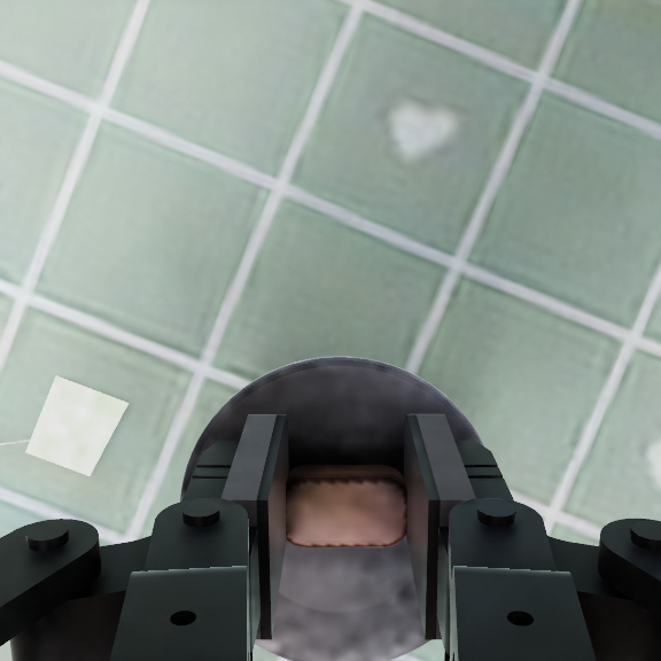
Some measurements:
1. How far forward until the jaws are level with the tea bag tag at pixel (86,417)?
Close to 6.8cm.
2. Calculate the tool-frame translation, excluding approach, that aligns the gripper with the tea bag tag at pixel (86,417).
You'd move 6.5cm to the left and 1.4cm down.
